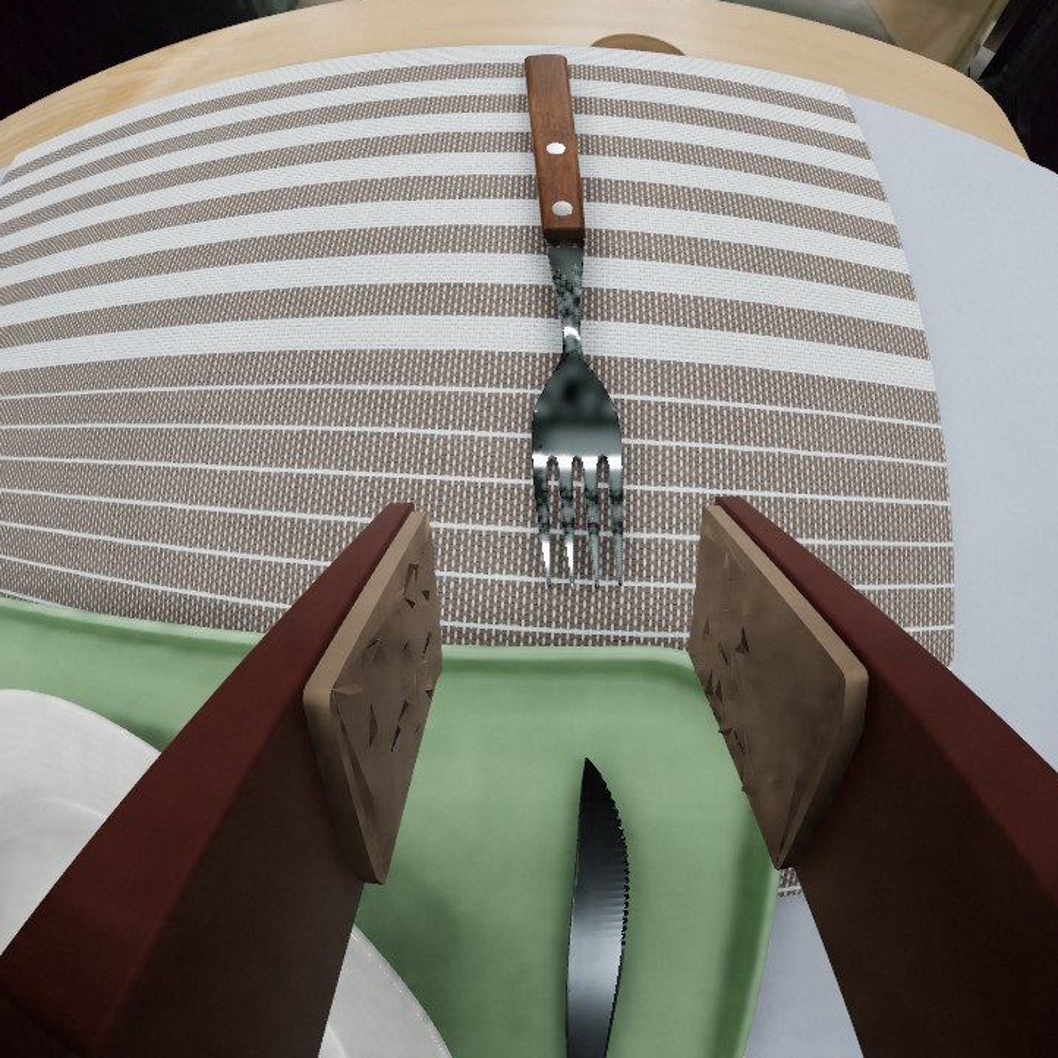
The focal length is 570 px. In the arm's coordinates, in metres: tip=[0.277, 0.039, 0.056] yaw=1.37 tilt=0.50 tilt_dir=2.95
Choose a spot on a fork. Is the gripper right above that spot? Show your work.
Fork: pixel (573, 409)
Spot straight below the gripper: (555, 598)
Gap right in the image ≈ 0.006 m
Gap up in the image ≈ 0.049 m
Image right, in the arm's axes = (cos(yaw), sin(yaw)) = (cos(1.37), sin(1.37)) = (0.199, 0.980)
Image up, in the arm's axes = (-sin(yaw), cos(yaw)) = (-0.980, 0.199)
Move = gap right × image right + gap up × image up = 0.006 × (0.199, 0.980) + 0.049 × (-0.980, 0.199) = (-0.047, 0.016) m
New position = tip + move = (0.277, 0.039) + (-0.047, 0.016) = (0.230, 0.055) m
Distance to move = √((-0.047)² + 0.016²) = 0.050 m
Lined up (within 0.02 m)? 0.050 ≥ 0.02, so no
